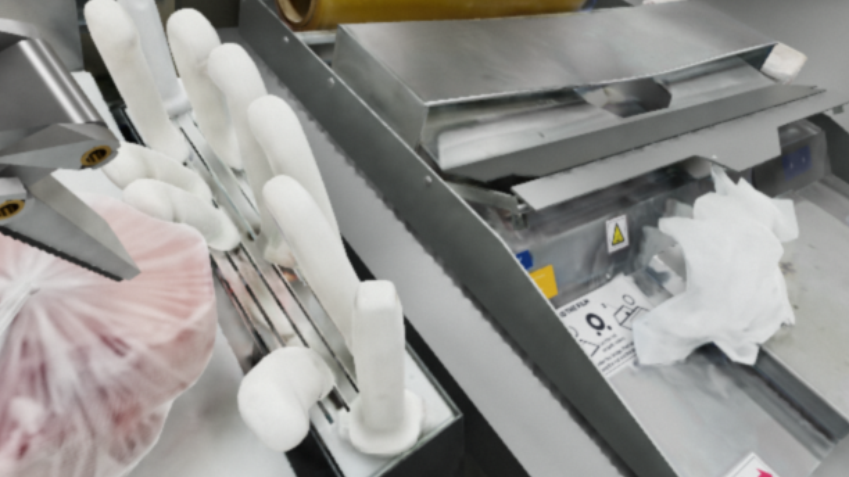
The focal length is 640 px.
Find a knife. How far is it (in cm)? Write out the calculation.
Location: (280, 391)
Endpoints: (256, 366), (309, 418)
Size in the image = √((309 - 256)² + (418 - 366)²) = 74 px
Physical size ≈ 3.0 cm
Depth = focal length × physical size / size in the image = 640 × 3.0 / 74 = 25.9 cm
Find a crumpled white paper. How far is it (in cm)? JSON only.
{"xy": [737, 319], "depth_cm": 40.1}
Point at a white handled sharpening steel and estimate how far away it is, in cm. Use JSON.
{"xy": [375, 332], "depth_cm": 25.8}
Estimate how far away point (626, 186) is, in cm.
49.8
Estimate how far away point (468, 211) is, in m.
0.401
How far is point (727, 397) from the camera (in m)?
0.399
